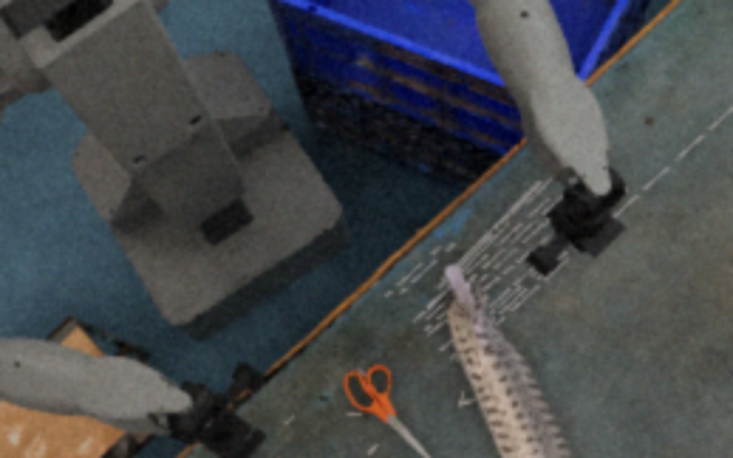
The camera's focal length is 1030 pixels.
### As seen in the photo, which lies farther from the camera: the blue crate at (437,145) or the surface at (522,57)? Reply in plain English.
That's the blue crate at (437,145).

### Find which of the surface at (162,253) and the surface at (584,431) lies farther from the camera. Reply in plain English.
The surface at (162,253) is further away.

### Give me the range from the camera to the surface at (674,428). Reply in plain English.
1.67m, roughly.

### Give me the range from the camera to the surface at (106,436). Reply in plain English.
About 2.02m.

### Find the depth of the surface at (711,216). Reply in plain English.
Around 1.78m.

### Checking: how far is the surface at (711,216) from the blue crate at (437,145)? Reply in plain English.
The distance is about 0.87m.

